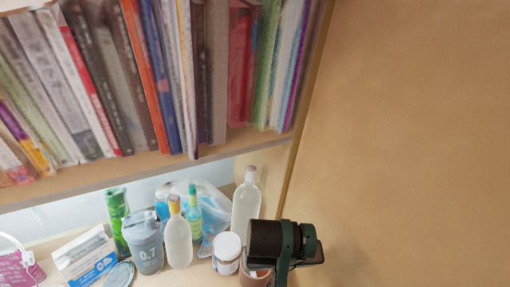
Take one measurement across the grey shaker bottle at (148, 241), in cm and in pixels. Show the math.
Physical span ≈ 8.8 cm
Opposite edges: (127, 243), (162, 241)
Span in pixels = √((162 - 127)² + (243 - 241)²) = 35 px
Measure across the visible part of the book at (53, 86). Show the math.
Physical span ≈ 2.6 cm
Opposite edges: (45, 91), (62, 83)
Span in pixels = √((62 - 45)² + (91 - 83)²) = 19 px
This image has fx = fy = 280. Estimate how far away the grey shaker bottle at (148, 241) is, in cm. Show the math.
Depth = focal length · physical span / span in pixels = 280 · 8.8 / 35 = 70.4 cm
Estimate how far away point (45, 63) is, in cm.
37.1
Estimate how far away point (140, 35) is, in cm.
37.9
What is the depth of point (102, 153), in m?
0.488
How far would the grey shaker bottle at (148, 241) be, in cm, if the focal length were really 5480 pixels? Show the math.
Depth = focal length · physical span / span in pixels = 5480 · 8.8 / 35 = 1377.8 cm
